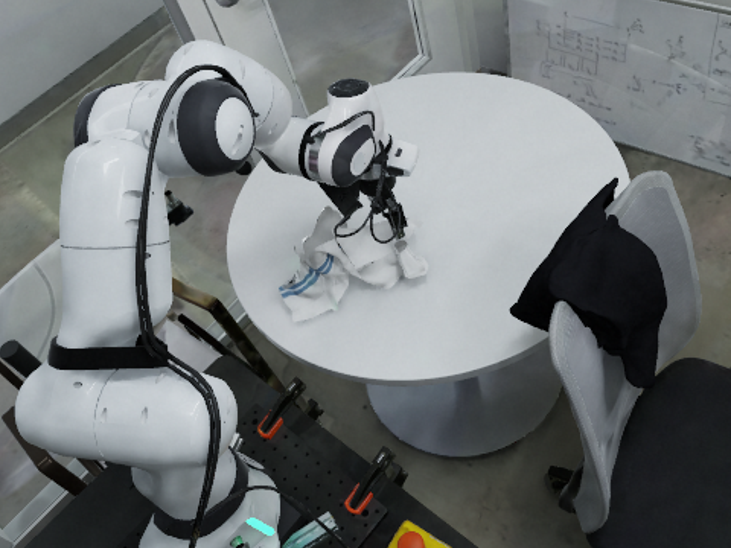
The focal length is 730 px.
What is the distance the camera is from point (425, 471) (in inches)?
78.28

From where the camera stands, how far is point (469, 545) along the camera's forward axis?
104.5 centimetres

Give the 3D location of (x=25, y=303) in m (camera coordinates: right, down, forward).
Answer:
(-0.756, 0.066, 1.687)

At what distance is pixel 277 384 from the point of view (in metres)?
1.936

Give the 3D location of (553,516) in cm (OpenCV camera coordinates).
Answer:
(47.5, 61.4, 183.2)

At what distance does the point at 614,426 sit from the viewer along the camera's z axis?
4.082 ft

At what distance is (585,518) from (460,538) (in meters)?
0.428

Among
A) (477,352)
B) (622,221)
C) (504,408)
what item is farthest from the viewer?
(504,408)

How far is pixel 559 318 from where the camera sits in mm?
1033

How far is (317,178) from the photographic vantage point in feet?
3.959

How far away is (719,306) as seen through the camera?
2.077m

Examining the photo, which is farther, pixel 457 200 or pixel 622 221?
pixel 457 200

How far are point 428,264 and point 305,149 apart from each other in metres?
0.433

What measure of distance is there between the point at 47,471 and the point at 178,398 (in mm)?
956

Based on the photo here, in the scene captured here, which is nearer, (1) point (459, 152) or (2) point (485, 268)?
(2) point (485, 268)

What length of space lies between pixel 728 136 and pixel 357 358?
1561 mm

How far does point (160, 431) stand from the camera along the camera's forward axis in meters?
0.774
